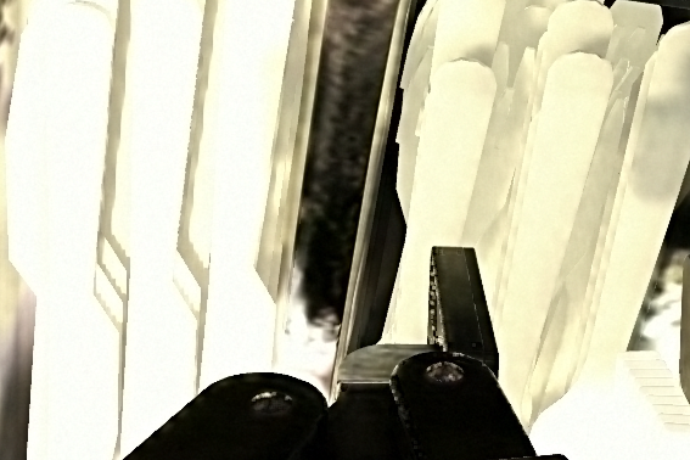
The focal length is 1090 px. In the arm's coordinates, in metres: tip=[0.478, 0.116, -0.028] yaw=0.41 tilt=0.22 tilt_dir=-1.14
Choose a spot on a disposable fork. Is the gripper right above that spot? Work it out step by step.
Disposable fork: at (533, 273)
Where the gripper would land: (534, 145)
Offset right in the picture ~ 0.002 m
Offset up in the picture ~ -0.029 m
Picture right, in the arm's axes = (cos(yaw), sin(yaw)) = (cos(0.41), sin(0.41)) = (0.917, 0.399)
Picture up, in the arm's axes = (-sin(yaw), cos(yaw)) = (-0.399, 0.917)
Move = offset right * picture right + offset up * picture up = 0.002 * (0.917, 0.399) + (-0.029) * (-0.399, 0.917) = (0.013, -0.026) m
Target = tip + move = (0.478, 0.116) + (0.013, -0.026) = (0.491, 0.090) m
Length of the move = sqrt(0.013**2 + (-0.026)**2) = 0.029 m
Lined up (within 0.02 m)? 0.029 >= 0.02, so no
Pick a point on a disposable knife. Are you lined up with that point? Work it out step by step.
Disposable knife: at (78, 402)
Where the gripper would land: (534, 145)
Offset right in the picture ~ -0.098 m
Offset up in the picture ~ -0.074 m
Picture right, in the arm's axes = (cos(yaw), sin(yaw)) = (cos(0.41), sin(0.41)) = (0.917, 0.399)
Picture up, in the arm's axes = (-sin(yaw), cos(yaw)) = (-0.399, 0.917)
Move = offset right * picture right + offset up * picture up = -0.098 * (0.917, 0.399) + (-0.074) * (-0.399, 0.917) = (-0.060, -0.107) m
Target = tip + move = (0.478, 0.116) + (-0.060, -0.107) = (0.418, 0.009) m
Length of the move = sqrt((-0.060)**2 + (-0.107)**2) = 0.123 m
Lined up (within 0.02 m)? 0.123 >= 0.02, so no
